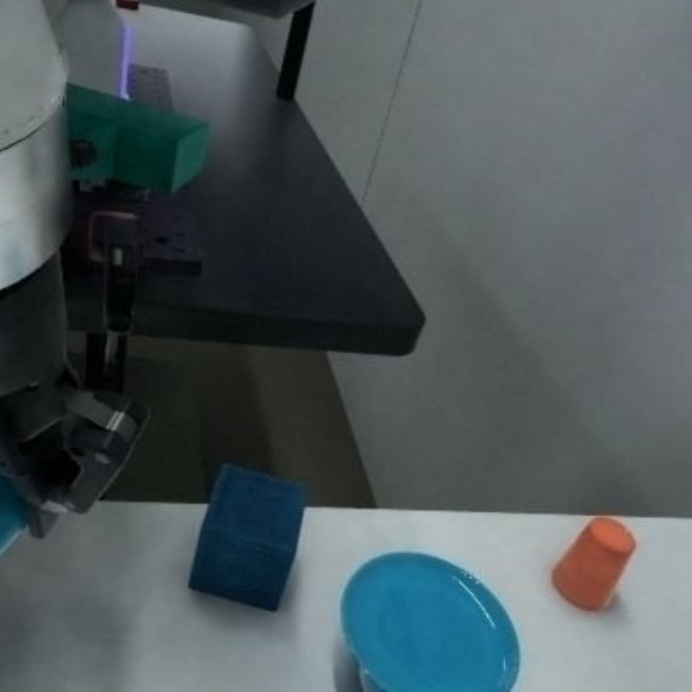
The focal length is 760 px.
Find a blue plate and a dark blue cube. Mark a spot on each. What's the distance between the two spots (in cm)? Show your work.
Blue plate: pixel (426, 643), depth ≈ 40.1 cm
Dark blue cube: pixel (236, 548), depth ≈ 42.4 cm
Difference across the image ≈ 11.1 cm
Depth difference = 42.4 − 40.1 = 2.3 cm
Distance = √(difference across the image² + depth difference²) = √(11.1² + 2.3²) = 11.3 cm
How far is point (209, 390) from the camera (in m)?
1.662
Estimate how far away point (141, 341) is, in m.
1.753
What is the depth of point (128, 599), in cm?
43.1
